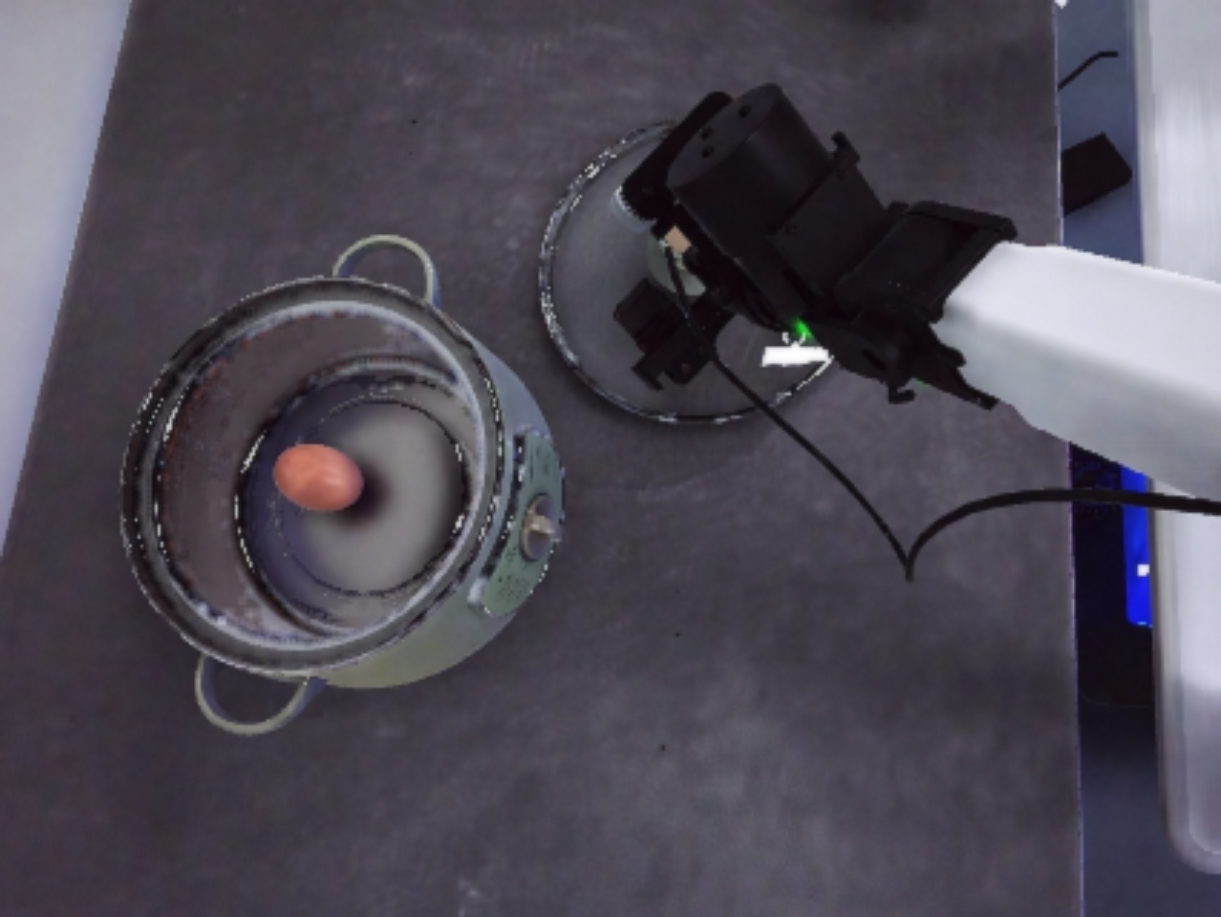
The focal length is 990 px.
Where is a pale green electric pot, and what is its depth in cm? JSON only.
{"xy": [437, 442], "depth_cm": 66.4}
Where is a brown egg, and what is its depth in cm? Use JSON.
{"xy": [336, 474], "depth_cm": 63.2}
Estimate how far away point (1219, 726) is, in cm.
59.2
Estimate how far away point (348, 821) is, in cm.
66.4
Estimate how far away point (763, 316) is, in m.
0.486
